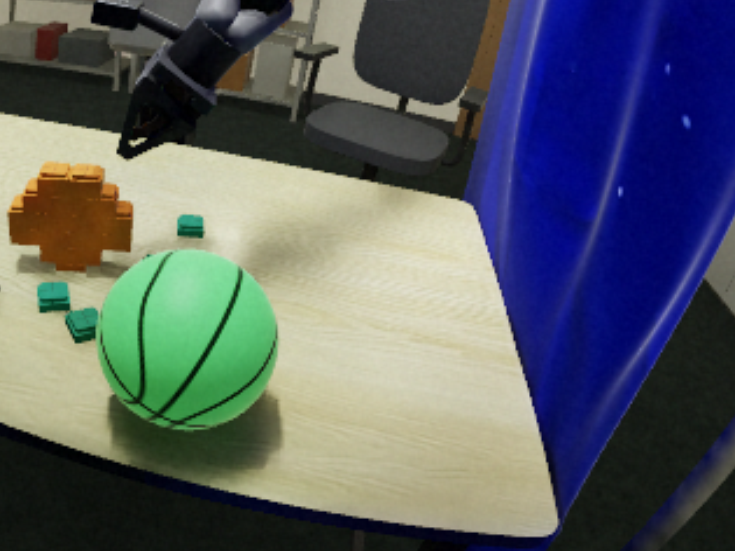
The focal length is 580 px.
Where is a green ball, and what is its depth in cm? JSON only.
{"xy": [199, 358], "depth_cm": 35.8}
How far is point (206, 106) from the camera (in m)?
0.494
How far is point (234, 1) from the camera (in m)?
0.497
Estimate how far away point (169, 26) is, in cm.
49.7
